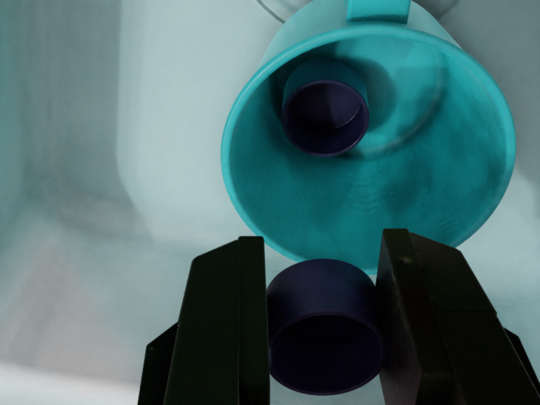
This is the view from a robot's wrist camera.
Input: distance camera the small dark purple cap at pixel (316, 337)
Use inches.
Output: 5.1 inches
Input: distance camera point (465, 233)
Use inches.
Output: 5.8 inches
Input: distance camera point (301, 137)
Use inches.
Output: 6.8 inches
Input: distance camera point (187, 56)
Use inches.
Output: 6.9 inches
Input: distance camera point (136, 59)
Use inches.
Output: 6.9 inches
